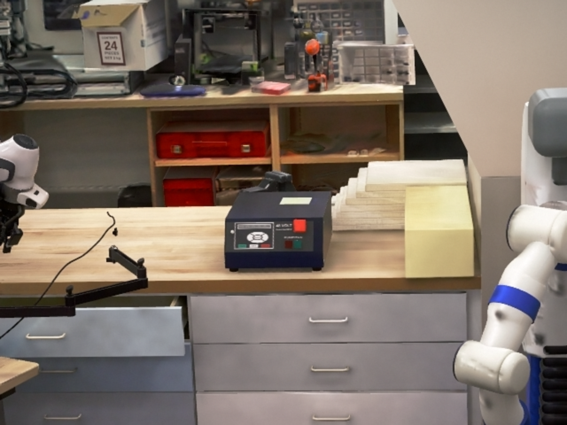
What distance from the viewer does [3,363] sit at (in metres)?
3.579

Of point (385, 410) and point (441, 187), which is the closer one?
point (385, 410)

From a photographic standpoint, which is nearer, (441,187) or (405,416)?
(405,416)

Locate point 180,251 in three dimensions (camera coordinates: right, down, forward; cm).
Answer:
(-30.7, 11.5, 405.8)

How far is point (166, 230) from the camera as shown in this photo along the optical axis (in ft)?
14.065

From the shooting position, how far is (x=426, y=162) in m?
4.415

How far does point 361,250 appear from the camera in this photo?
13.082 ft

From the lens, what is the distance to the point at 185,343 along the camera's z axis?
3833 millimetres

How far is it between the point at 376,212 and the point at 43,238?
103.9 cm

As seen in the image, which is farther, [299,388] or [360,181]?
[360,181]

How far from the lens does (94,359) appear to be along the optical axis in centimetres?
385.9

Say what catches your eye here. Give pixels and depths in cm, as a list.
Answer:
- dark box (295, 230): 378.4 cm
- yellow foam block (438, 238): 367.2 cm
- drawer (235, 369): 383.5 cm

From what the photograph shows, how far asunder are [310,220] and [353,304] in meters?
0.261

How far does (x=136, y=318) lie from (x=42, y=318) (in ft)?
0.864

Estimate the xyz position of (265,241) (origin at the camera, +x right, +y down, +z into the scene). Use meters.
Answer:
(-0.051, 0.080, 3.800)

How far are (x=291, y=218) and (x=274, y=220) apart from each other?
0.048m

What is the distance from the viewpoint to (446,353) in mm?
3765

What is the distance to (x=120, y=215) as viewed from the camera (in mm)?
4493
